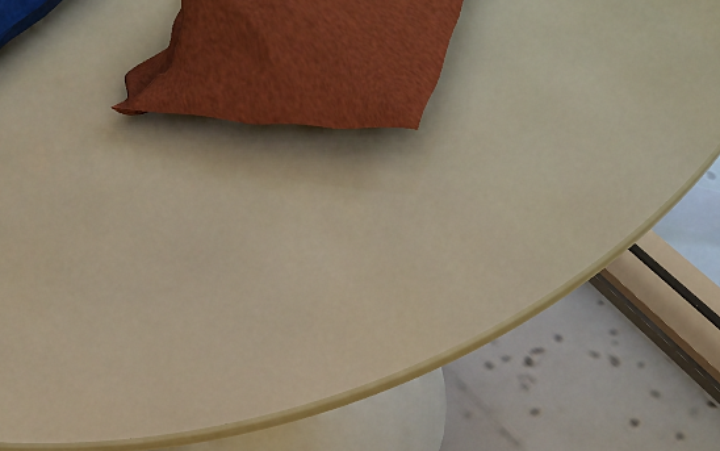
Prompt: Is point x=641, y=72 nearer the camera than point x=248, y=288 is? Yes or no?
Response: no

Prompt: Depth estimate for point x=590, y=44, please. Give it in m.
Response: It's about 0.405 m away.

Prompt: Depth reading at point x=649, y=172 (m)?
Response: Looks like 0.360 m.

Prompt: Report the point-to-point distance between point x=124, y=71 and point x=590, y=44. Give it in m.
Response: I get 0.217 m.

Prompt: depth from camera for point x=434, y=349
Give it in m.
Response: Estimated at 0.316 m.

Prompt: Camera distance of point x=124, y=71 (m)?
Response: Point x=124, y=71 sits about 0.405 m away.

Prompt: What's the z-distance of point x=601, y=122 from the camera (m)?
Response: It's roughly 0.377 m from the lens.

